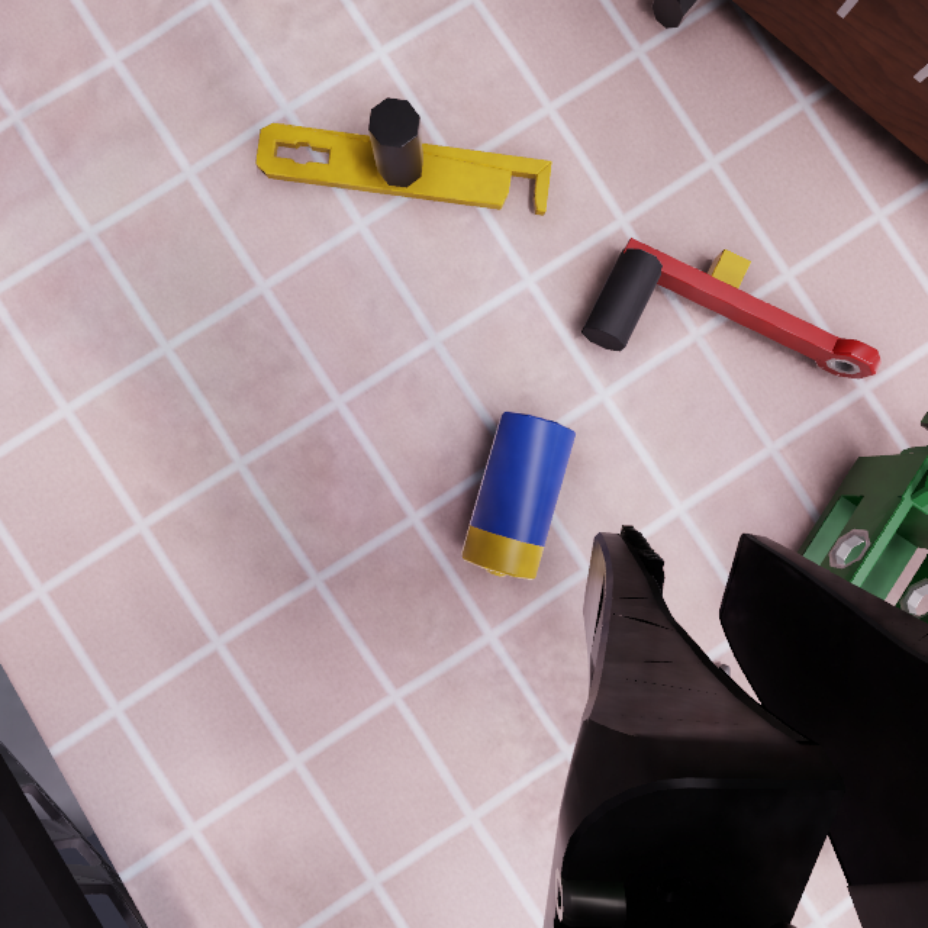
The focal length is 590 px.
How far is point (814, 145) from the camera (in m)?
0.209
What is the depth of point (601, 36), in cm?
20.9
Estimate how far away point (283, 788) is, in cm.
19.7
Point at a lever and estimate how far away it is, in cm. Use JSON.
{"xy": [780, 328], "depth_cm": 19.3}
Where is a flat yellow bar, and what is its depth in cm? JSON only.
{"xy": [432, 170], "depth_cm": 20.1}
